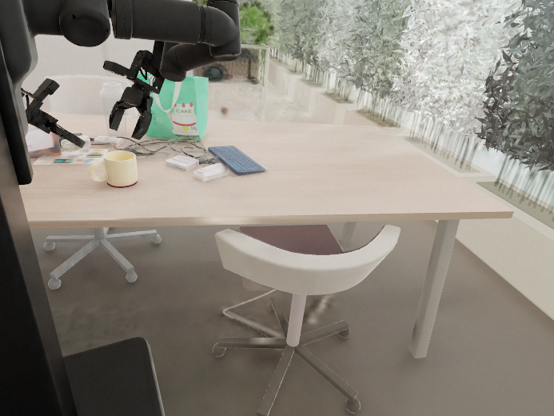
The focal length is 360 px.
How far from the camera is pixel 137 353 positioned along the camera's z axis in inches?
47.59

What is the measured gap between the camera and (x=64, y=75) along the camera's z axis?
71.14 inches

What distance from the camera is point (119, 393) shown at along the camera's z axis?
1.083 metres

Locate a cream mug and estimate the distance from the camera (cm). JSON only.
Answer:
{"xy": [117, 166], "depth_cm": 109.0}

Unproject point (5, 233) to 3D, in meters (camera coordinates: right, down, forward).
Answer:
(-0.414, 0.038, 0.554)

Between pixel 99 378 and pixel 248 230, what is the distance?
0.727m

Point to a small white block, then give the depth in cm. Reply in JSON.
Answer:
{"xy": [216, 171], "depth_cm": 125.6}

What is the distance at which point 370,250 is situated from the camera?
3.434ft

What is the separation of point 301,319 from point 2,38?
3.959 feet

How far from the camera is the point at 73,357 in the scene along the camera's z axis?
117.5 centimetres

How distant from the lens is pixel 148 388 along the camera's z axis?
43.53 inches

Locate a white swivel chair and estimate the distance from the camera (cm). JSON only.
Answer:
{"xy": [271, 266], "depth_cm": 97.0}

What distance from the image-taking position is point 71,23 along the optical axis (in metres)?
0.640

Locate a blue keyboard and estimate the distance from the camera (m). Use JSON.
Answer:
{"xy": [229, 158], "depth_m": 1.387}

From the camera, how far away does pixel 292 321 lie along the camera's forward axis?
140.0 centimetres

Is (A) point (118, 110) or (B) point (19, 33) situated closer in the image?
(B) point (19, 33)

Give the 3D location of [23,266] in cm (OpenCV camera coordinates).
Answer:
(-42.8, 9.8, 61.5)

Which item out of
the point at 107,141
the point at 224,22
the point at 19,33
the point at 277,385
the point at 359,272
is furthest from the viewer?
the point at 107,141

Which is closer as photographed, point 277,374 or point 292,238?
point 277,374

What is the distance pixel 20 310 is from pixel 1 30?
0.459 metres

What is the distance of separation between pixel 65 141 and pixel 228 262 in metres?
0.711
